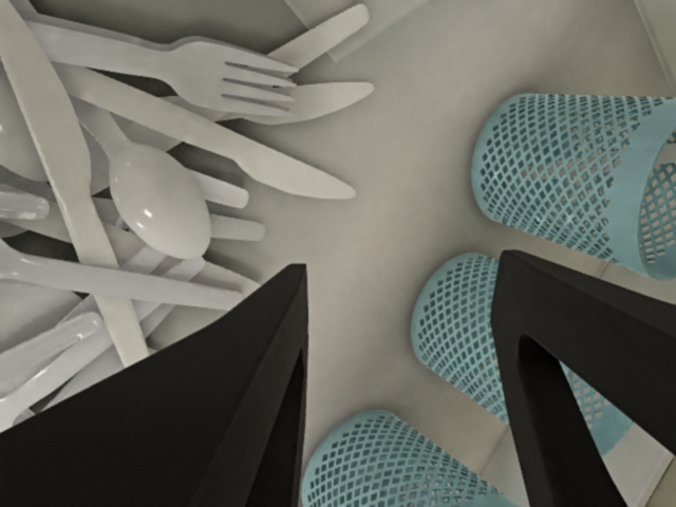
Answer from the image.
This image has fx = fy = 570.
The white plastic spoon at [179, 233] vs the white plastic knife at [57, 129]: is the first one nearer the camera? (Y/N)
N
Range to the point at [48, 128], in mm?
Approximately 201 mm
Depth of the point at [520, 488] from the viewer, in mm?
Approximately 427 mm
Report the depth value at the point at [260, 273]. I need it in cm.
Approximately 28.7 cm
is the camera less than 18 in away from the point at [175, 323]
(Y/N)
Y
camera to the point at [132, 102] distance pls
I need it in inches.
Approximately 8.7 in
